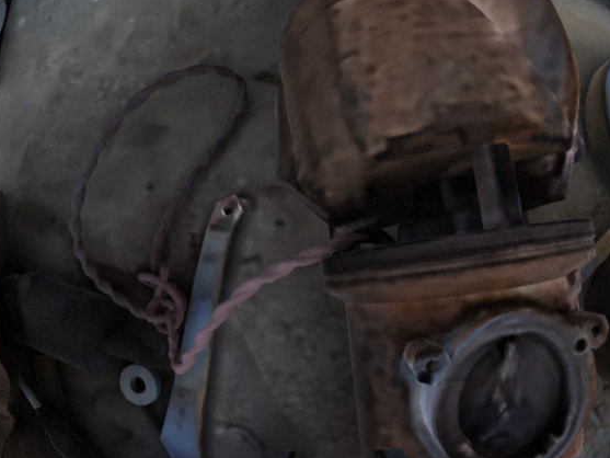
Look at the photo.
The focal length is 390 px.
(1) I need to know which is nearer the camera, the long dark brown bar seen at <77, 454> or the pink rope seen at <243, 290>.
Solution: the pink rope
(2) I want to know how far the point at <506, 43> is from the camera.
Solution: around 13.5 cm
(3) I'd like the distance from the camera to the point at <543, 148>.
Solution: around 14.6 cm
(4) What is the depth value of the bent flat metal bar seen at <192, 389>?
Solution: around 26.8 cm
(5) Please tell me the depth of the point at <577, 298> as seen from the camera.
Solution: around 14.5 cm
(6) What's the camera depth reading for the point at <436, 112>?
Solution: around 13.7 cm
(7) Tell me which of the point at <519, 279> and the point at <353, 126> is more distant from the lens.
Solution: the point at <353, 126>
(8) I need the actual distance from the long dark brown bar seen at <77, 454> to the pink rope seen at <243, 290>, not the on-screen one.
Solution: around 23.0 cm
